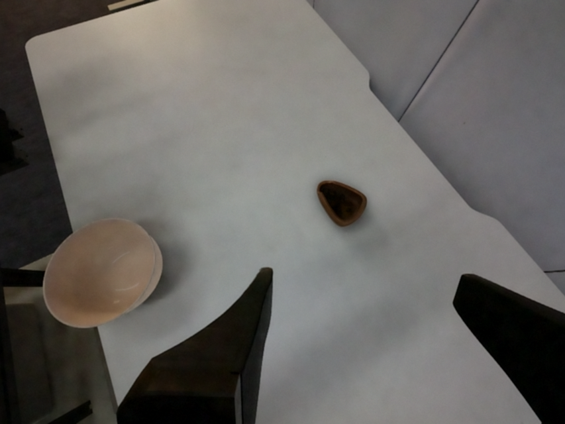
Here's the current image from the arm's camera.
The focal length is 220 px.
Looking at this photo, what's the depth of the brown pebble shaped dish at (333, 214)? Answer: 38.6 centimeters.
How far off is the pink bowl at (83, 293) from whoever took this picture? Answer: 35.4 centimeters.
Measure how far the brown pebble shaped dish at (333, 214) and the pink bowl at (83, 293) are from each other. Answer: 40.9 centimeters.
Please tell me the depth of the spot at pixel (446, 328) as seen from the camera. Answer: 34.8 centimeters.
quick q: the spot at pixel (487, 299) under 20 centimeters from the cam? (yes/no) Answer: Yes.
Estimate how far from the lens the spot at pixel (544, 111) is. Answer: 28.3 centimeters.
